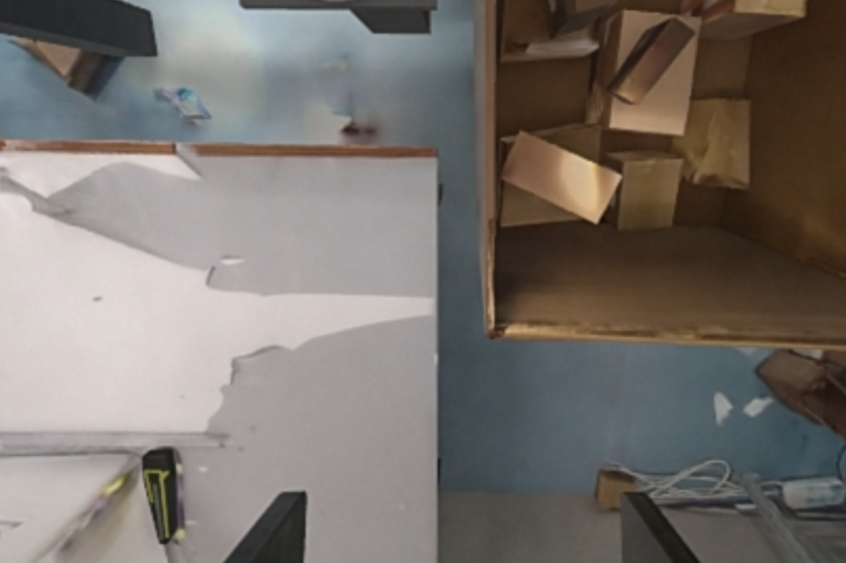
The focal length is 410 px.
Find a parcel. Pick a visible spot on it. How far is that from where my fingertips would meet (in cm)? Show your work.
Where the fingertips would meet: at (463, 500), depth ≈ 12.7 cm
Parcel: at (589, 195), depth ≈ 66.3 cm
Forward = object depth - fingertip depth = 66.3 - 12.7 = 53.6 cm
Right of the fingertips ≈ 20.0 cm
Down from the fingertips ≈ -13.9 cm
Distance = √(forward² + right² + down²) = √(53.6² + 20.0² + (-13.9)²) = 58.9 cm
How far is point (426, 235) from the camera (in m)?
0.485
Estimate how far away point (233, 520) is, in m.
0.589
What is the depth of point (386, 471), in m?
0.567
